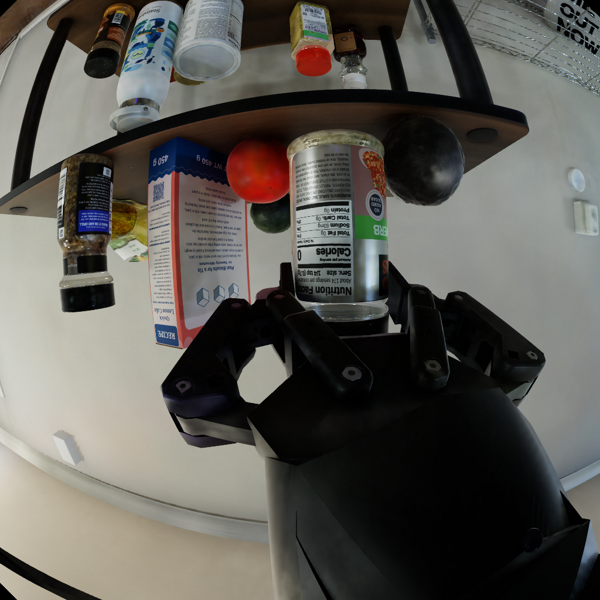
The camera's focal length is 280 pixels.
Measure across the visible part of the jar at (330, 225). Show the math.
True size ≈ 4.9 cm
Endpoints: (290, 227), (387, 223)
Size in pixels = √((387 - 290)² + (227 - 223)²) = 97 px
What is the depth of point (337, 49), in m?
0.363
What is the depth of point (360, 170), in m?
0.124
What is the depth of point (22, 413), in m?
0.809
